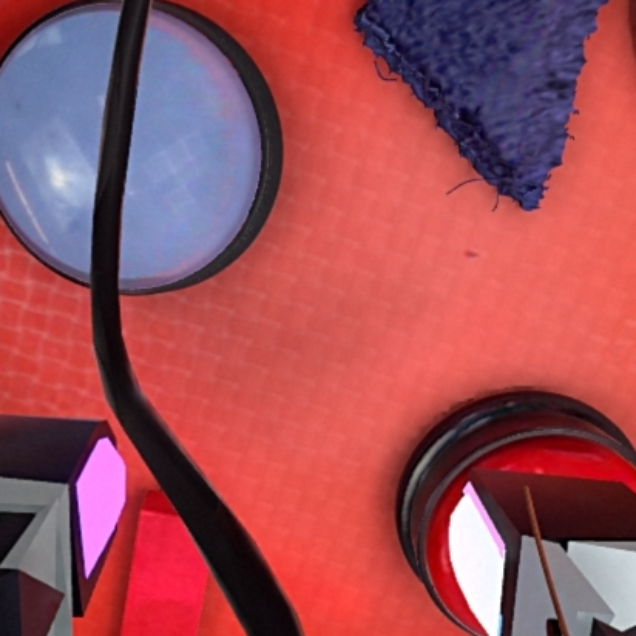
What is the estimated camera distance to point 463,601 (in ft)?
0.672

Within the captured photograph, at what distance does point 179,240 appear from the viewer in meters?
0.173

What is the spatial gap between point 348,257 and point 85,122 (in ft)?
0.283

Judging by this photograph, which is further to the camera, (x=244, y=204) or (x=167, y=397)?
(x=167, y=397)

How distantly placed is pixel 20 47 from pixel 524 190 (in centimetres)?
13.9

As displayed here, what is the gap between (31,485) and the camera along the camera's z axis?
0.288ft

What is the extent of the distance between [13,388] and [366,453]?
116 mm

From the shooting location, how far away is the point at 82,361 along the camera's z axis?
0.214 m

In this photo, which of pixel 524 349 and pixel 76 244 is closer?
pixel 76 244

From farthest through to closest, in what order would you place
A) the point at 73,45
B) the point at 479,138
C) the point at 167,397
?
the point at 167,397
the point at 479,138
the point at 73,45

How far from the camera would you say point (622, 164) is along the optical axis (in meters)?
0.209

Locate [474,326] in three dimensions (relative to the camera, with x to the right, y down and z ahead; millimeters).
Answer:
(49, 3, 218)

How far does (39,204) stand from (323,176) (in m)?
0.081

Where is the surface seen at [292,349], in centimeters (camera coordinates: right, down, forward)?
(-0.8, 1.0, 21.7)

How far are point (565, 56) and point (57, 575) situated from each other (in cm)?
17.7

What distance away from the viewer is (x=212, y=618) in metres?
0.239

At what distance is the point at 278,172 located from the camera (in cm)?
19.5

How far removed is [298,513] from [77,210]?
0.124 meters

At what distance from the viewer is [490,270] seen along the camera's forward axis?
214mm

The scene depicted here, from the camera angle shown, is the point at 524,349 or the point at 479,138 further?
the point at 524,349

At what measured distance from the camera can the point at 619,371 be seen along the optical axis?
0.224m

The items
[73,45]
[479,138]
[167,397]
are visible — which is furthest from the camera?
[167,397]

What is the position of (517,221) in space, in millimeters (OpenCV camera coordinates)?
(60, -29, 211)
